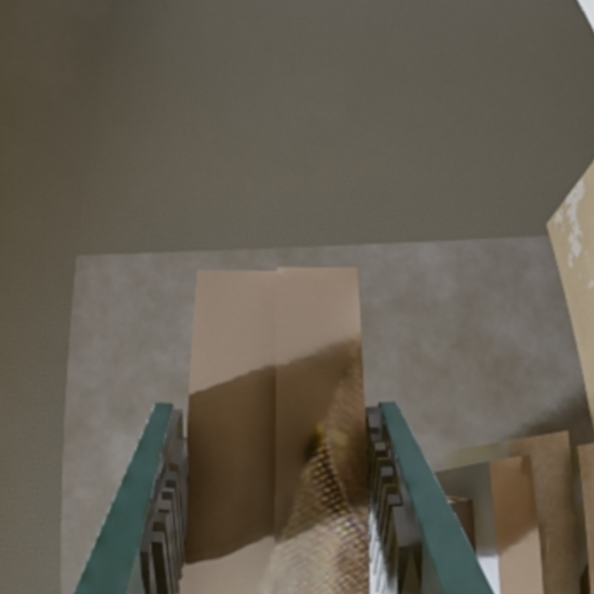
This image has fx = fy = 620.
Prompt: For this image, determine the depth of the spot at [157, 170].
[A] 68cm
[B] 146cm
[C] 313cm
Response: [B] 146cm

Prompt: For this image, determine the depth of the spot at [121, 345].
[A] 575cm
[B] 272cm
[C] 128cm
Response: [C] 128cm

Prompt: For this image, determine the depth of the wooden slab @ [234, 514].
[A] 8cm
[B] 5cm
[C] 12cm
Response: [C] 12cm

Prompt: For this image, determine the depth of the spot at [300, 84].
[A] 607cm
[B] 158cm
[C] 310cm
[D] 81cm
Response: [B] 158cm

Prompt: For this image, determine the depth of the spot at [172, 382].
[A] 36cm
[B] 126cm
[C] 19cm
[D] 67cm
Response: [B] 126cm

